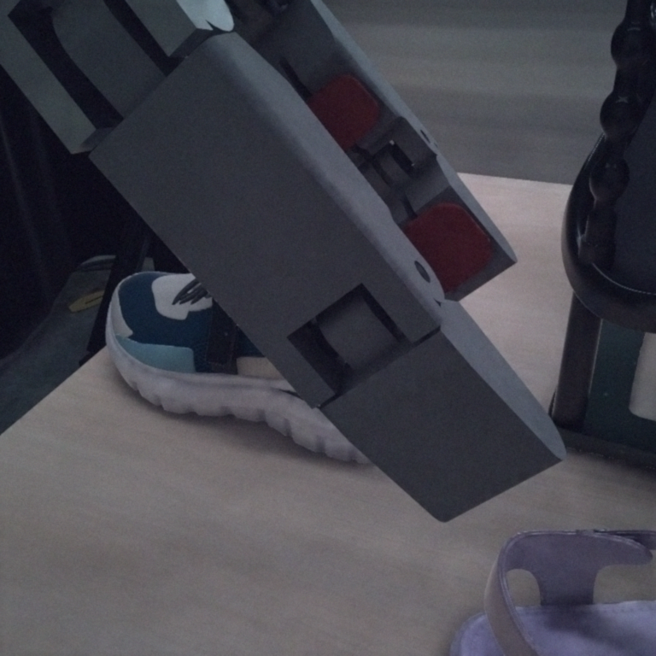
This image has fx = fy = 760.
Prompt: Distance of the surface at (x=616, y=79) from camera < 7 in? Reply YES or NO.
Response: NO

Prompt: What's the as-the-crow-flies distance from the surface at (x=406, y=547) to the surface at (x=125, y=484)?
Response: Approx. 5.9 in

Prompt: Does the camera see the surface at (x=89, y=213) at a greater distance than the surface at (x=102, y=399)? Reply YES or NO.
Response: YES

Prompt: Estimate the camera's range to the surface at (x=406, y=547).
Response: Approx. 13.9 in

